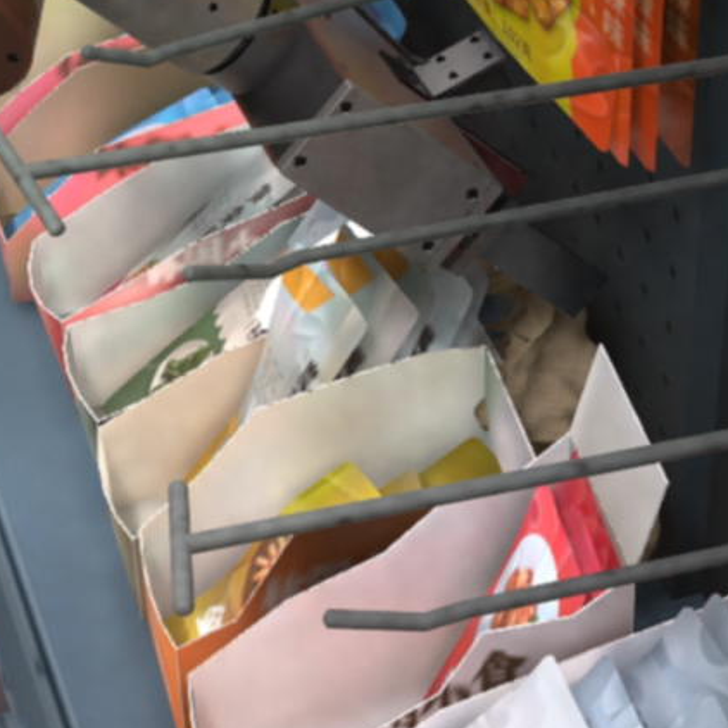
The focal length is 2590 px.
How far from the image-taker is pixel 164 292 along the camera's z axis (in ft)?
3.972

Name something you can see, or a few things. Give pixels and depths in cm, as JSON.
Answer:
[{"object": "hanging orange yellow bag", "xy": [616, 16], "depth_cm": 91.3}]

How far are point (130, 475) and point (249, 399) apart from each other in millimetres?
70

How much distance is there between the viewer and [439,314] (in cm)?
110.1

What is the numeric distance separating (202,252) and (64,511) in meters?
0.136

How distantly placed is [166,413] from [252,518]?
0.079 m

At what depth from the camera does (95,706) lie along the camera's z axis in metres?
1.103

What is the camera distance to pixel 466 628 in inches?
41.45

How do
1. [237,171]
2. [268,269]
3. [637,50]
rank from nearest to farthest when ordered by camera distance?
[268,269] < [637,50] < [237,171]

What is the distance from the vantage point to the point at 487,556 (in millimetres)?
1035

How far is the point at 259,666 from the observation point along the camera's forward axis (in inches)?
40.91

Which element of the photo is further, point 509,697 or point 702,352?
point 702,352

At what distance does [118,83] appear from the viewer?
1.317 meters

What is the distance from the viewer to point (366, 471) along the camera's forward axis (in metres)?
1.111

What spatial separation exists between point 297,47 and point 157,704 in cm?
29.4

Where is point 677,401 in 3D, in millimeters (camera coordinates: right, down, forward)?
(129, 15, 1071)

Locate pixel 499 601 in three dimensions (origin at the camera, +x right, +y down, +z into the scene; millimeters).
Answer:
(29, 51, 557)

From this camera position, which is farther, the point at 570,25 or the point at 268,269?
the point at 570,25
